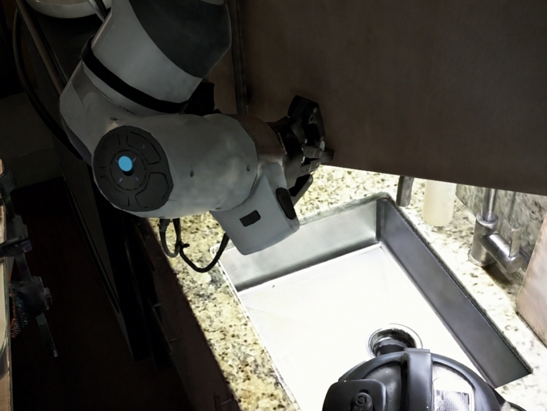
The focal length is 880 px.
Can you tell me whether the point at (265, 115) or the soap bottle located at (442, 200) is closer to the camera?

the point at (265, 115)

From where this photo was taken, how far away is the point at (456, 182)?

approximately 0.99 m

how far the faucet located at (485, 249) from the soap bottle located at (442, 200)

approximately 0.13 m

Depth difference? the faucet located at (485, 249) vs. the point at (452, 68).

approximately 0.77 m

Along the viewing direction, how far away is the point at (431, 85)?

approximately 0.91 m

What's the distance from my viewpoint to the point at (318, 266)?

approximately 1.92 m

